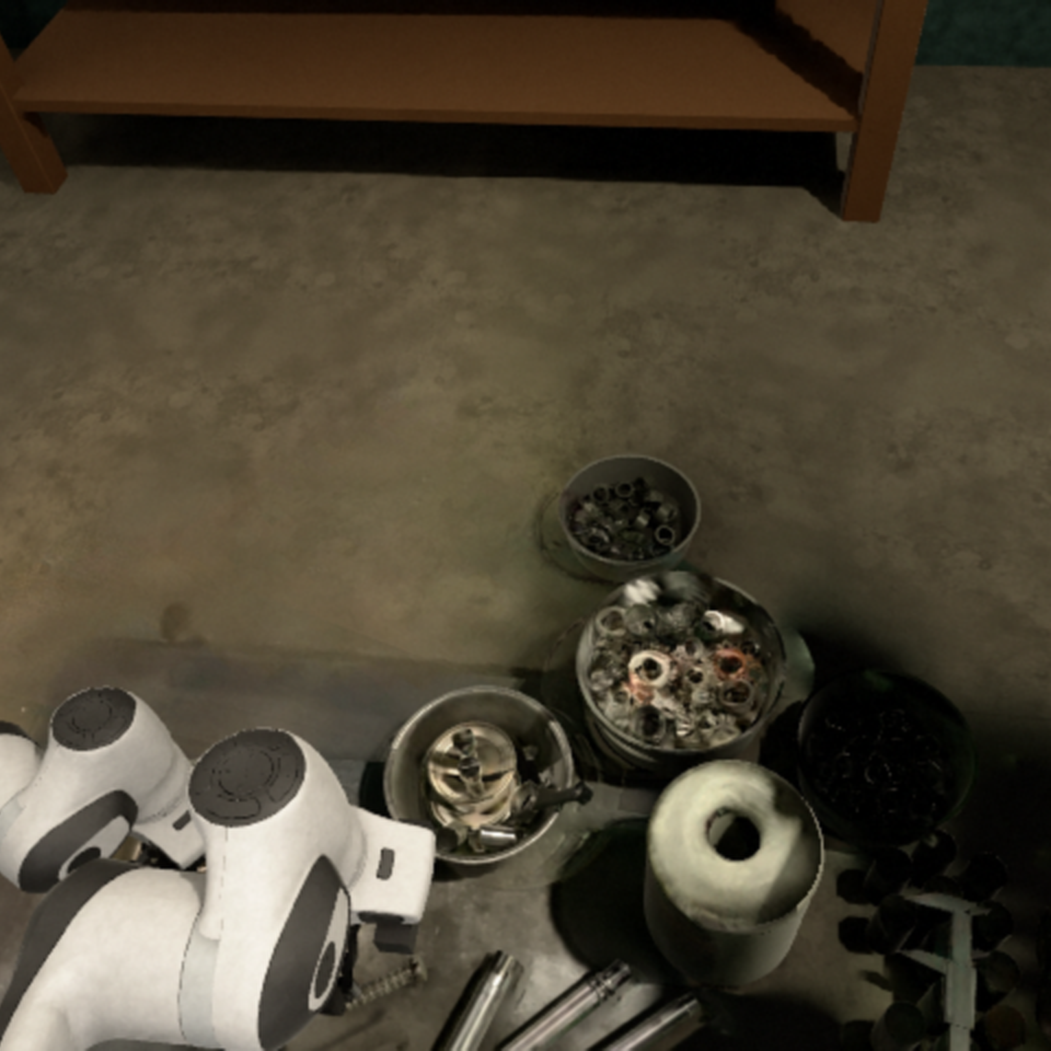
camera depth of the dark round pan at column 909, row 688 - 1.284 m
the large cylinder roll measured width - 0.169 m
